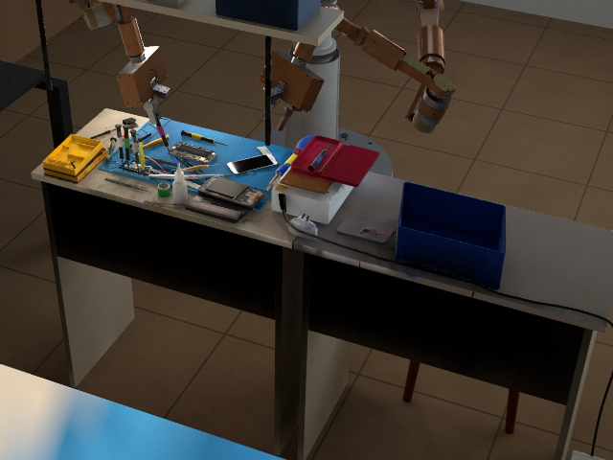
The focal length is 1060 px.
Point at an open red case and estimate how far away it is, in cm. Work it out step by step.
Location: (354, 170)
Edges: (294, 150), (369, 169)
Apparent size = sqrt((369 - 294)^2 + (169 - 150)^2) = 77 px
True size ≈ 20.3 cm
Distance = focal length * true size / apparent size = 1060 * 20.3 / 77 = 279.5 cm
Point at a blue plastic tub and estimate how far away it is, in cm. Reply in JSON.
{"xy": [460, 234], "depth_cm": 255.6}
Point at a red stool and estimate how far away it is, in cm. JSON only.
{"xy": [512, 402], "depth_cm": 299.4}
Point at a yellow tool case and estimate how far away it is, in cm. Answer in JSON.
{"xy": [80, 154], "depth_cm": 276.0}
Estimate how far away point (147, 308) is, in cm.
347.0
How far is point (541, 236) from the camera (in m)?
2.566
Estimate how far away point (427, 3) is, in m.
2.738
